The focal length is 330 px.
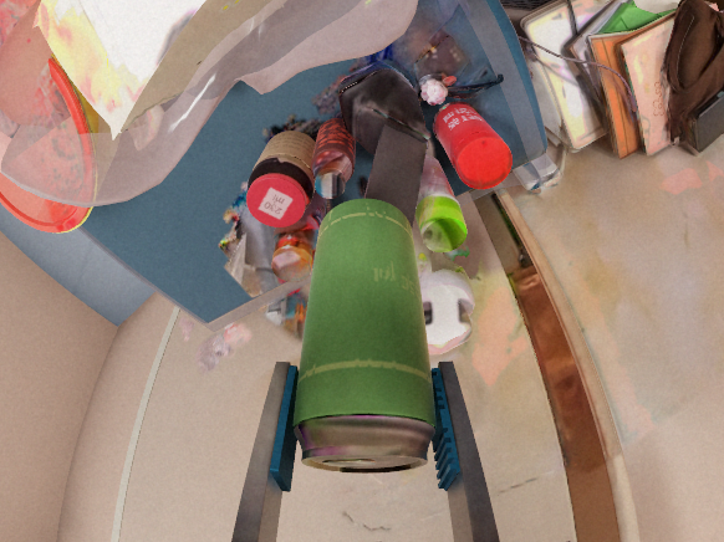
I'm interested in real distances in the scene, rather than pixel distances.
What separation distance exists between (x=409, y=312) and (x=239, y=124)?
27.2cm

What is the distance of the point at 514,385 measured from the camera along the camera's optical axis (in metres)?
0.230

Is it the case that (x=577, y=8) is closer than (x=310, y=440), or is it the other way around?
(x=310, y=440)

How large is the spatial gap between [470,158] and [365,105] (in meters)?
0.093

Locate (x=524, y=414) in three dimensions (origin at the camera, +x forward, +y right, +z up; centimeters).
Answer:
(21.1, 12.3, -10.9)

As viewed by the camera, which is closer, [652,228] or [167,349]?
[652,228]

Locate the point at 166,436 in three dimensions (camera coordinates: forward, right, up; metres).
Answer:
(0.494, -0.378, -0.321)

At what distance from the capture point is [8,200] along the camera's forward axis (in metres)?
0.221

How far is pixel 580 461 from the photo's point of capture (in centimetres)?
16.1

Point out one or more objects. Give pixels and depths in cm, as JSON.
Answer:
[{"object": "black pouch", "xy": [398, 117], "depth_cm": 24.5}, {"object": "small reddish-brown bottle", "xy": [341, 154], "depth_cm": 24.2}, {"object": "brown cloth", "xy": [683, 88], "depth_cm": 21.7}, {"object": "white flower charm", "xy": [434, 83], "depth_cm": 25.0}, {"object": "green can", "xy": [361, 405], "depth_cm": 9.4}]

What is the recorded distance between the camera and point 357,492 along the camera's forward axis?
0.811 ft

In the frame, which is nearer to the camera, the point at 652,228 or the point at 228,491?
the point at 652,228

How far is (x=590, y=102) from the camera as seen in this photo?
1.134 ft

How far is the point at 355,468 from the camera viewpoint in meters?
0.120

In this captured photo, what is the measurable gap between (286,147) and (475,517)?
28.5 cm

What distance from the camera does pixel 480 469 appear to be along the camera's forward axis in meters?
0.085

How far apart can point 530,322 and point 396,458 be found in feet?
0.656

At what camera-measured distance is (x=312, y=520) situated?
25.0cm
